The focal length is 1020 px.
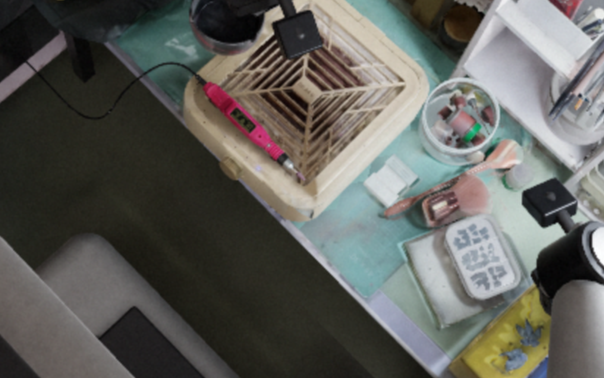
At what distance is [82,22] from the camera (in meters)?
1.257

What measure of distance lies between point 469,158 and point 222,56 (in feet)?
1.074

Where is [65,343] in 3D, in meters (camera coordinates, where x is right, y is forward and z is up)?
(-0.142, 0.604, -0.093)

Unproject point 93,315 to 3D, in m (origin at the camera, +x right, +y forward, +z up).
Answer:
(-0.280, 1.350, -0.170)

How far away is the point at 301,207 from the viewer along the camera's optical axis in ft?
3.765

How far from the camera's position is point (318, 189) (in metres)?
1.157

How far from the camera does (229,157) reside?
1.171m

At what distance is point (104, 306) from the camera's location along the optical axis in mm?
1355

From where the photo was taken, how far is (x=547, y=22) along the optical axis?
1078 mm

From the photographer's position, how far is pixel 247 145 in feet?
3.817

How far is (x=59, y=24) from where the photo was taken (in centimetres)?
125.5

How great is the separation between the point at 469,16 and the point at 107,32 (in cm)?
45.2

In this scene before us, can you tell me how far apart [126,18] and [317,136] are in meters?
0.290

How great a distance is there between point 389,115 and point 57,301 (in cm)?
63.8

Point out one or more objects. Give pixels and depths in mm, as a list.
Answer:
- long pink utensil (505, 150): 1251 mm
- whitish-grey flat rectangle (450, 295): 1202 mm
